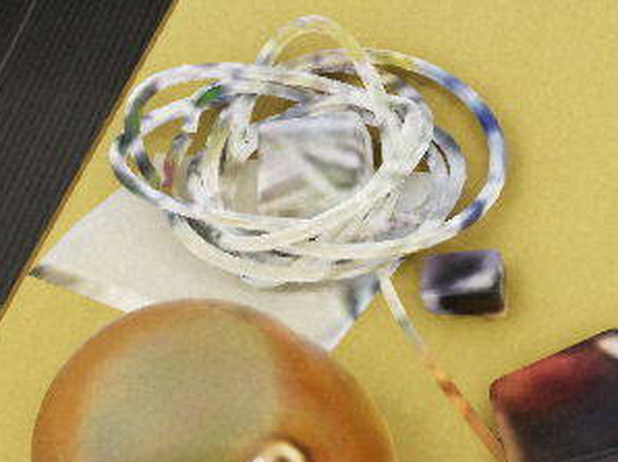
Q: Distance from the dark flat block at <604, 384> to the small rectangular block at <457, 278>?
A: 3 in
Q: Is the small rectangular block at <457, 278> small enough across to fit a 0.7 in opening?
A: no
Q: please estimate depth for the small rectangular block at <457, 278>
A: 20 in
